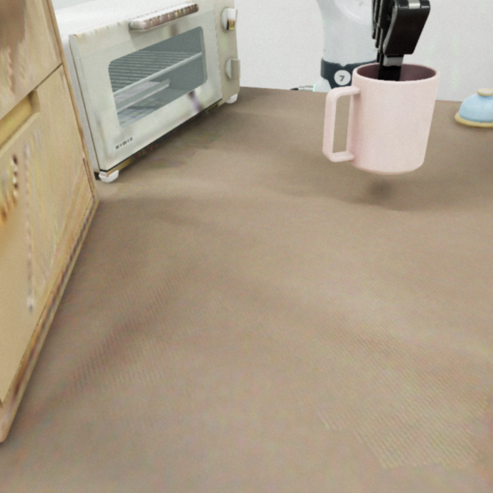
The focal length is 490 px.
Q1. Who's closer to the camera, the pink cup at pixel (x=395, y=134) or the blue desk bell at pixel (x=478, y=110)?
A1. pink cup

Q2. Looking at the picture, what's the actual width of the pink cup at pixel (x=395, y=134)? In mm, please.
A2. 102

